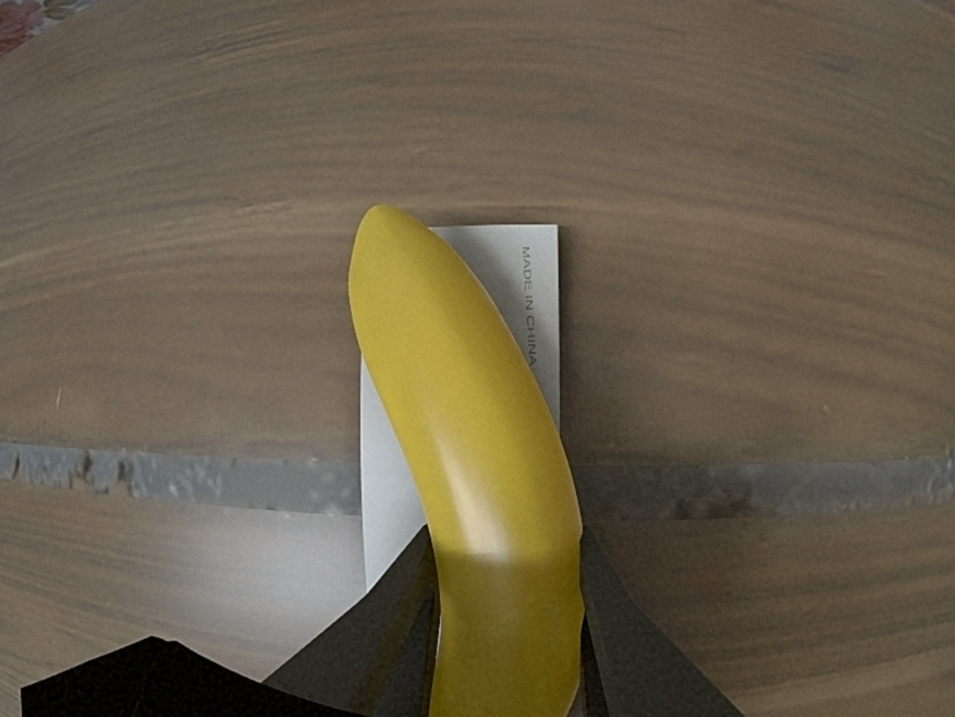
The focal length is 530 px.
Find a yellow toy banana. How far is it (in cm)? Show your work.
Location: (494, 417)
Edges: (420, 498), (570, 471)
Size in pixels = sqrt((570 - 420)^2 + (498 - 471)^2) = 152 px
Physical size: about 3.3 cm
Depth = focal length * physical size / size in pixels = 530 * 3.3 / 152 = 11.5 cm
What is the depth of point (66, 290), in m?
0.163
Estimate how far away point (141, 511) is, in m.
0.161
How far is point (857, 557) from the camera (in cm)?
16.2
